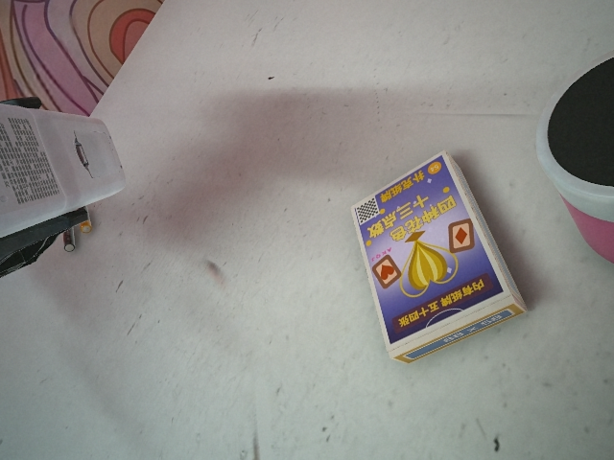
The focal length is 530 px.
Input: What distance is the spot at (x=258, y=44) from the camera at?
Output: ~48.7 cm
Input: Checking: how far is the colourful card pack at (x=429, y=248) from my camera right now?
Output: ~23.6 cm
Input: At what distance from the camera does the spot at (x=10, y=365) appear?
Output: ~49.6 cm
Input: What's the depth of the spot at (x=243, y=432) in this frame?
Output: ~27.9 cm
